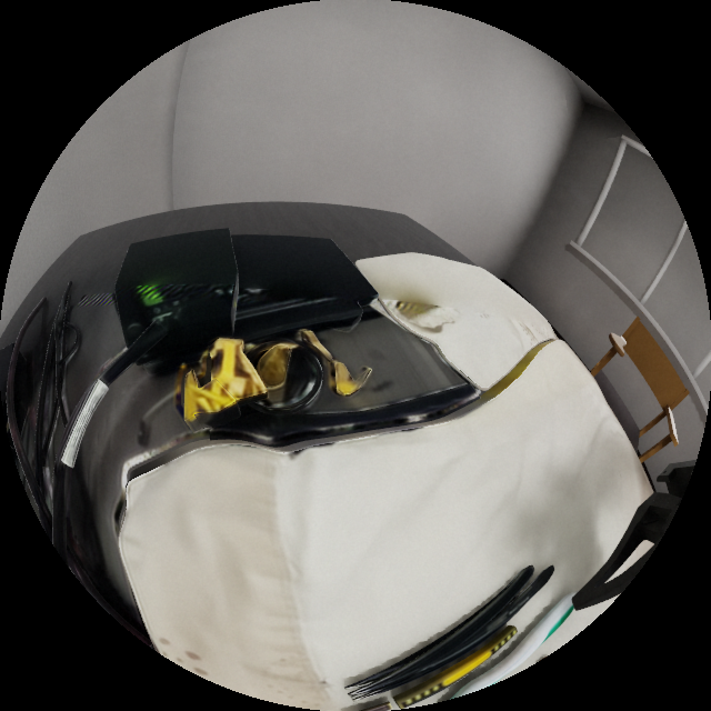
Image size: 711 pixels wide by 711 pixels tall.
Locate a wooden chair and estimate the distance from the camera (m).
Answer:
[627, 341], 0.826 m

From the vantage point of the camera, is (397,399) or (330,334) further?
(330,334)

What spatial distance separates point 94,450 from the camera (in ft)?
0.249

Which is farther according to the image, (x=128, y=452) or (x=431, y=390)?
(x=431, y=390)

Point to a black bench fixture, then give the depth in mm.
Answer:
[316,273], 219 mm

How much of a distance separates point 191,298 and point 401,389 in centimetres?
15.5

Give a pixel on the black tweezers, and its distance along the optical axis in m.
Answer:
(516, 582), 0.073 m

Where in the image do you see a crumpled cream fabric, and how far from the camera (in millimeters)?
(414,288), 236 millimeters

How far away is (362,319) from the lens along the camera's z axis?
20.5 cm

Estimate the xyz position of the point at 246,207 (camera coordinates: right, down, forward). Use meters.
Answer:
(-0.201, -0.273, 0.365)

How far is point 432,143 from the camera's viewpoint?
110.8 centimetres

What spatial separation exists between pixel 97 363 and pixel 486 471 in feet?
0.895

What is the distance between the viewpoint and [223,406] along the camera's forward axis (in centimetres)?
10.7

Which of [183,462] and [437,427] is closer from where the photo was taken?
[183,462]

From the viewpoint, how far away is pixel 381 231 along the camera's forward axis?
0.391 meters

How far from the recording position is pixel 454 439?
0.131 metres

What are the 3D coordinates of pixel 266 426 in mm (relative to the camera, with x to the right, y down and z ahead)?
(-47, 37, 121)

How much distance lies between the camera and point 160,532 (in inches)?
2.41

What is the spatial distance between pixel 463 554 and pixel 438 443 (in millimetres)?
65

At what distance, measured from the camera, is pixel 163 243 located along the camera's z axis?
0.583 feet

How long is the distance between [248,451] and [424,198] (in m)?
1.838
